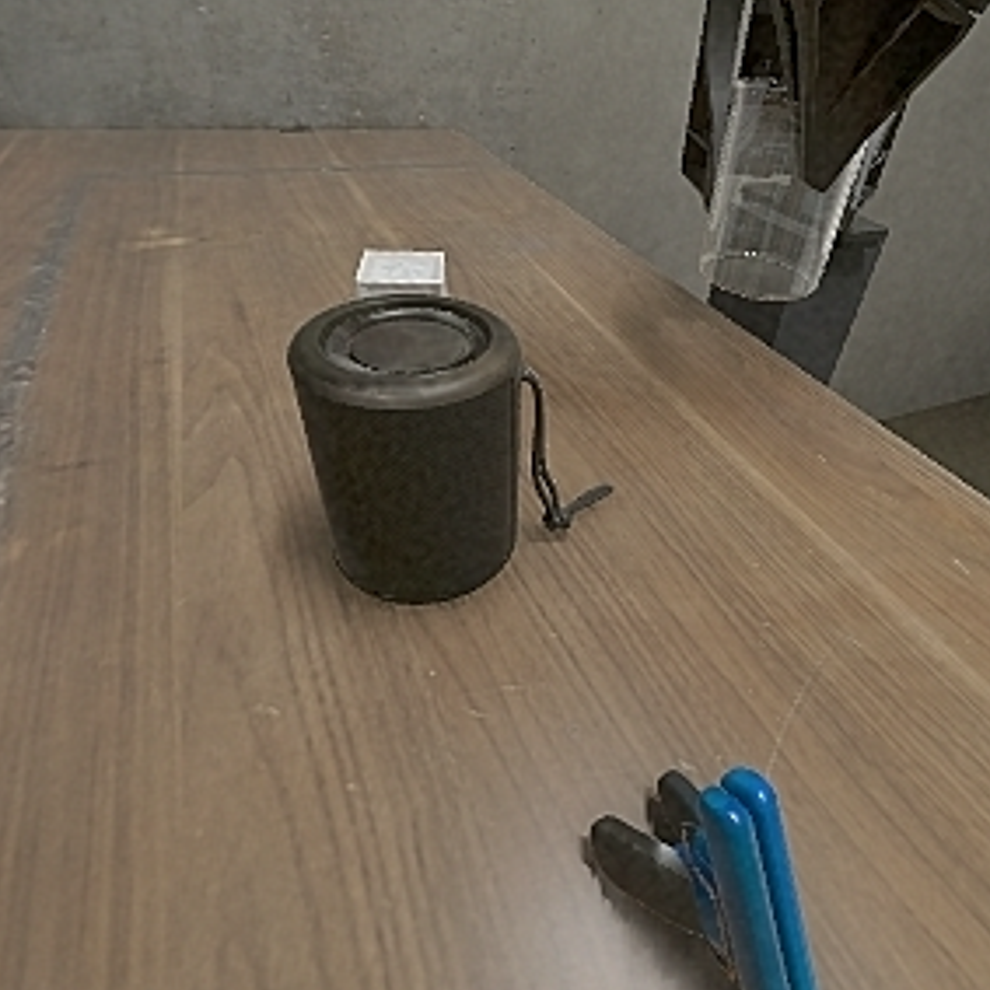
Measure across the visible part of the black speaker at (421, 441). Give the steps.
Actual size ≈ 12.2 cm
Edges: (336, 305), (502, 569)
Apparent size = √((502 − 336)² + (569 − 305)²) = 312 px
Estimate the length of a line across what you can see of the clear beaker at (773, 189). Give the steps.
Actual size ≈ 6.6 cm
Edges: (717, 179), (846, 203)
Apparent size = √((846 − 717)² + (203 − 179)²) = 131 px
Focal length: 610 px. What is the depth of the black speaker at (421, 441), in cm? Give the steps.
Distance = focal length × actual size / apparent size = 610 × 12.2 / 312 = 23.9 cm
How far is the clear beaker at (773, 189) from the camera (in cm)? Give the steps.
Distance = focal length × actual size / apparent size = 610 × 6.6 / 131 = 30.7 cm
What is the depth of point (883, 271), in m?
1.63
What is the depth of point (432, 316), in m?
0.23
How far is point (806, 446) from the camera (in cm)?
36.2
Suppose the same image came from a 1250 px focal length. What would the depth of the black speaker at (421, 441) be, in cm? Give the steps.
Distance = focal length × actual size / apparent size = 1250 × 12.2 / 312 = 48.9 cm
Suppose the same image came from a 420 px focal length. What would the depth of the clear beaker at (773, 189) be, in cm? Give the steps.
Distance = focal length × actual size / apparent size = 420 × 6.6 / 131 = 21.2 cm
